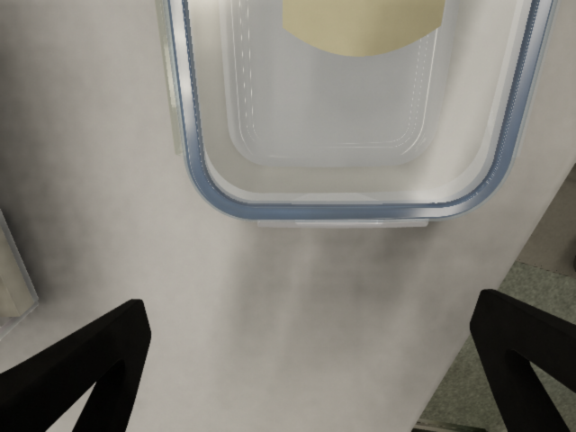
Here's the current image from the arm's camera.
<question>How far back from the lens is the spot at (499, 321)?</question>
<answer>Approx. 81 millimeters</answer>
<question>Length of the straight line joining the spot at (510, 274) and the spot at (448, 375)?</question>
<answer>Approx. 380 millimeters</answer>
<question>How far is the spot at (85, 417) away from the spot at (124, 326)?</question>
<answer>Approx. 20 millimeters</answer>
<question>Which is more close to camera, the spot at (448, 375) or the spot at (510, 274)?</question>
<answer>The spot at (510, 274)</answer>
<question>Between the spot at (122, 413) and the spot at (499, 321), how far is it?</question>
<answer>Approx. 91 millimeters</answer>
